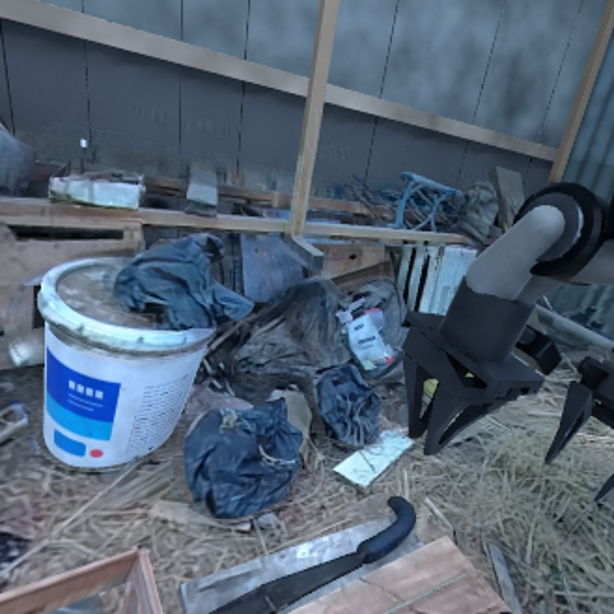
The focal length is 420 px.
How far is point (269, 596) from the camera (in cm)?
47.0
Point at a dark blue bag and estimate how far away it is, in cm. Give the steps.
Location: (353, 422)
Edges: (348, 364), (348, 443)
Apparent span = 443 - 364 = 79 px
True span ≈ 19.7 cm
Depth = focal length * true span / apparent span = 420 * 19.7 / 79 = 104.7 cm
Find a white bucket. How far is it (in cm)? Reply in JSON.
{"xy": [105, 415], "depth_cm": 76.9}
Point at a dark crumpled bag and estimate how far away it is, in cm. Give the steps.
Location: (178, 292)
Edges: (173, 239), (187, 326)
Apparent span = sqrt((187 - 173)^2 + (326 - 239)^2) = 88 px
True span ≈ 16.0 cm
Depth = focal length * true span / apparent span = 420 * 16.0 / 88 = 76.4 cm
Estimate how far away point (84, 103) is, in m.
1.24
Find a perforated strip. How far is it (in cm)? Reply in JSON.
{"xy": [6, 424], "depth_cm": 86.8}
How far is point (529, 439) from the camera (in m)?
1.10
